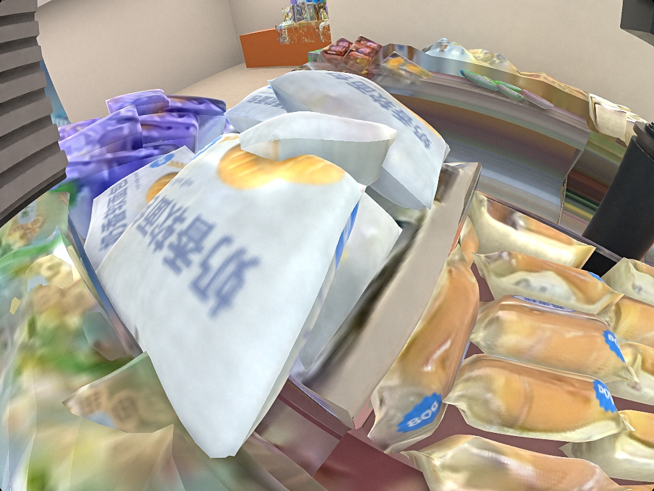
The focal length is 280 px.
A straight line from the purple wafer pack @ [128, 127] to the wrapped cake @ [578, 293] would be 38.5 cm long.
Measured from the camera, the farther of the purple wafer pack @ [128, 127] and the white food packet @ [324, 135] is the purple wafer pack.
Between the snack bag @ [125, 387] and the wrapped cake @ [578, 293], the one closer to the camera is the snack bag.
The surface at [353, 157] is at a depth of 12.0 cm.
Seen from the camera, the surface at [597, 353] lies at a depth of 11.6 cm.
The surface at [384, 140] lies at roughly 12.9 cm from the camera.
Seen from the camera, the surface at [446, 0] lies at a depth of 75.5 cm.
